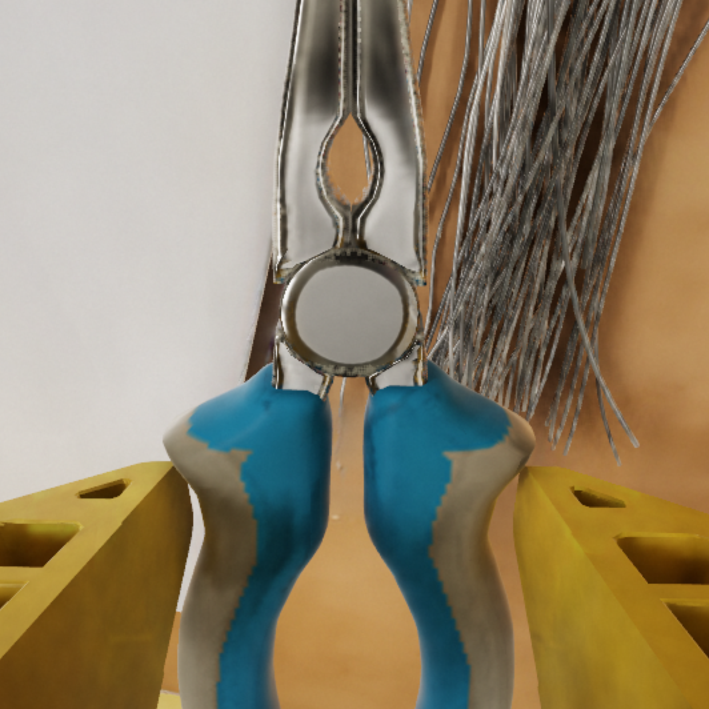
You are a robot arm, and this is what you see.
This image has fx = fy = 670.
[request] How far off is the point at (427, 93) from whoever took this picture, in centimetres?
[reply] 12.1
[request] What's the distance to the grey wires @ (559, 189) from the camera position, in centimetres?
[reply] 11.9
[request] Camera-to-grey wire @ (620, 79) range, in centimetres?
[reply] 11.1
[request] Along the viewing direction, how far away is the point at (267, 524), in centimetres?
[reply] 9.2
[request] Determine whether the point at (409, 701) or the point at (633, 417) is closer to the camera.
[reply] point at (633, 417)
